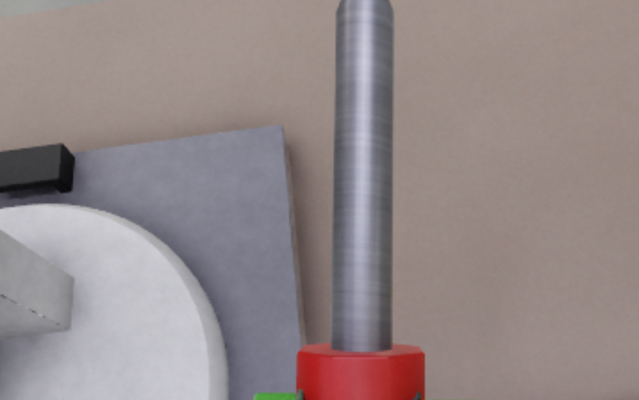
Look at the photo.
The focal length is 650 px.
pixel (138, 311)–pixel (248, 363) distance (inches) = 1.3
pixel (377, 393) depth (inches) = 3.0
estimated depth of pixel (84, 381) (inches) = 7.1
